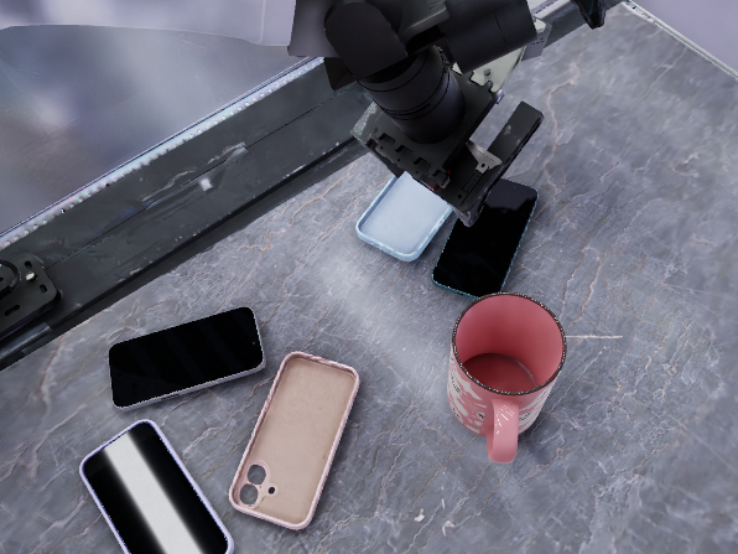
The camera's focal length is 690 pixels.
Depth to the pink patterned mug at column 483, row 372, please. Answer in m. 0.644
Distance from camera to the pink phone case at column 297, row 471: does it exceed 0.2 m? yes
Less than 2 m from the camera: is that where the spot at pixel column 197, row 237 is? yes
